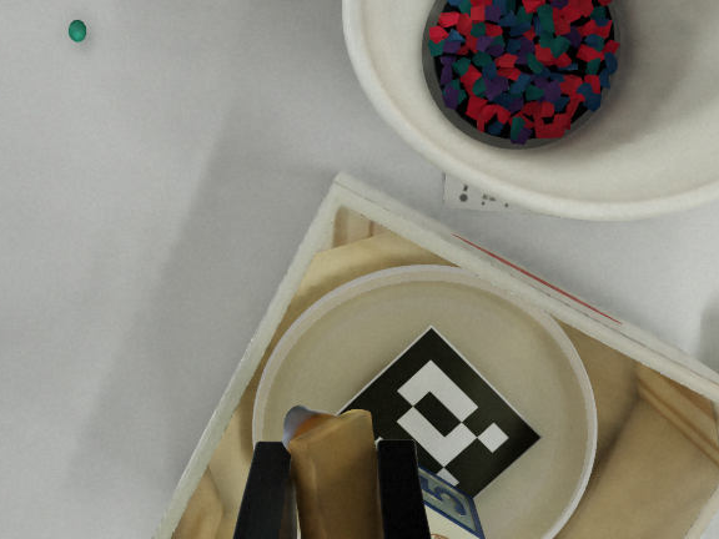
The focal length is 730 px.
- measured depth of the surface at column 358, row 20: 0.12 m
- the surface at column 74, row 283 camera distance: 0.25 m
- the surface at column 100, row 97 depth from viewpoint: 0.24 m
- dist the surface at column 623, row 522 to the surface at column 74, row 283: 0.20 m
- more remote of the surface at column 285, row 537 and the surface at column 574, row 524: The surface at column 574, row 524
- foreground pick, the surface at column 623, row 522 vs the surface at column 212, row 436: The surface at column 212, row 436
- direct distance the surface at column 212, row 436–the surface at column 100, row 97: 0.12 m
